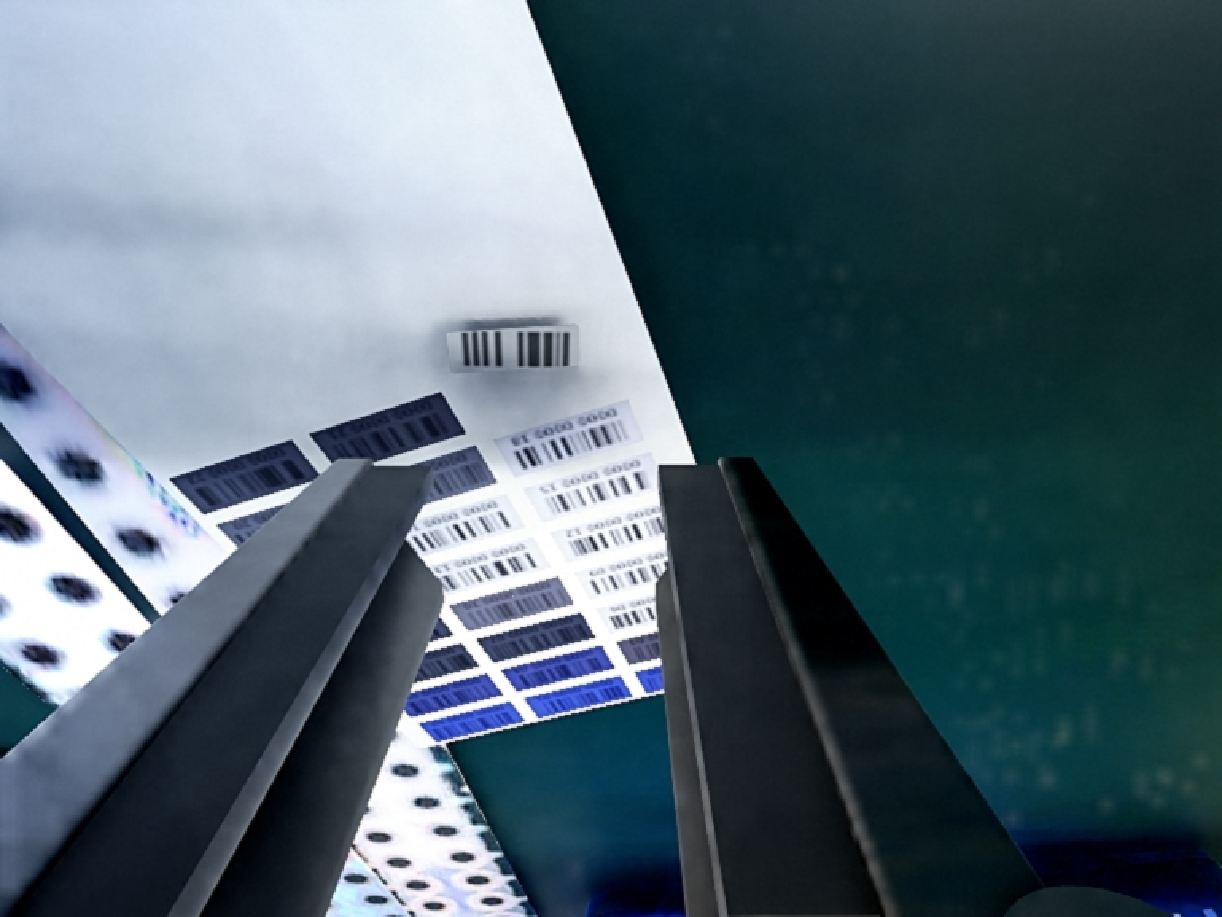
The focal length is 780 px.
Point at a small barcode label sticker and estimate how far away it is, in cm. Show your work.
Pixel: (471, 352)
Edge pixels: (448, 352), (579, 344)
Size in pixels = √((579 - 448)² + (352 - 344)²) = 131 px
Real size ≈ 1.8 cm
Distance = focal length × real size / size in pixels = 780 × 1.8 / 131 = 10.7 cm
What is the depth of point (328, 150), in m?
0.091
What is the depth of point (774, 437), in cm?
12.4
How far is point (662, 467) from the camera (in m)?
0.094
